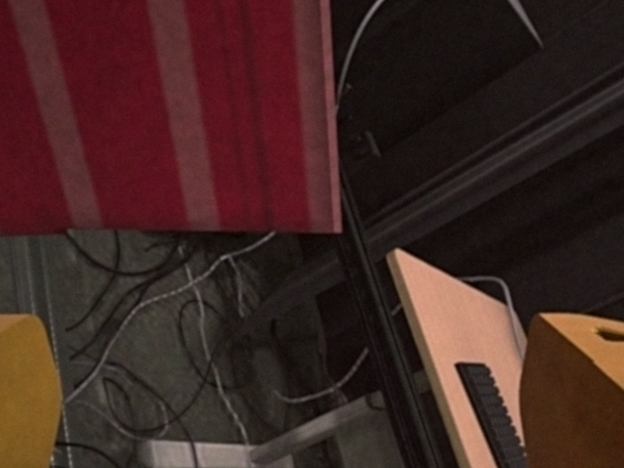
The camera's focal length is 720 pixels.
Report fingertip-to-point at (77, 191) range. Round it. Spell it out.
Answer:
Eight centimetres.
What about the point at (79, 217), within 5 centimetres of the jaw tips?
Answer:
No.
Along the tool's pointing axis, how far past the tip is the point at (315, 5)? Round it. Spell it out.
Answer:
Six centimetres.
